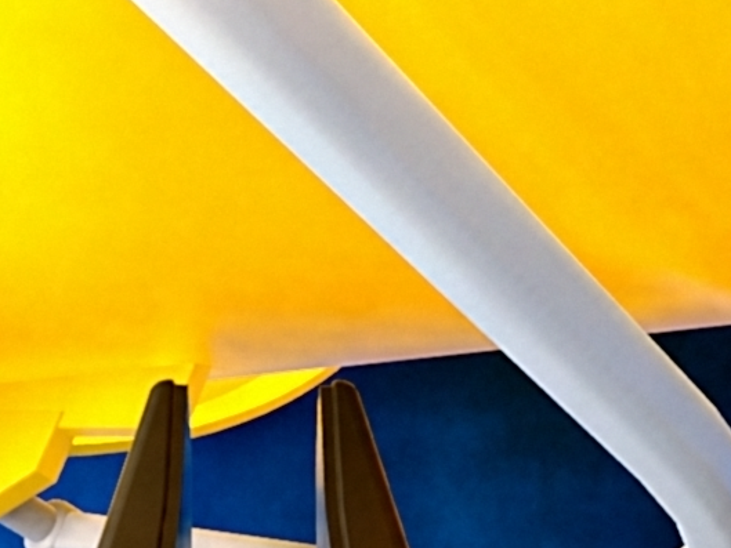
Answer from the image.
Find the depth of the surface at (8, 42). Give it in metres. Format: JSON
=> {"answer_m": 0.090}
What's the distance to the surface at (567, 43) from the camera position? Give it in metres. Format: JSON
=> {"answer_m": 0.075}
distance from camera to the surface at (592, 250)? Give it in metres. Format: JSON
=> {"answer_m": 0.098}
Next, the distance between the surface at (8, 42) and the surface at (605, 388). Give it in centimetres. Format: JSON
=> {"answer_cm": 4.2}
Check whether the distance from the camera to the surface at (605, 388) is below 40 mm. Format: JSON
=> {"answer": false}
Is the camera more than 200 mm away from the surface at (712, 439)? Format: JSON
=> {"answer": false}
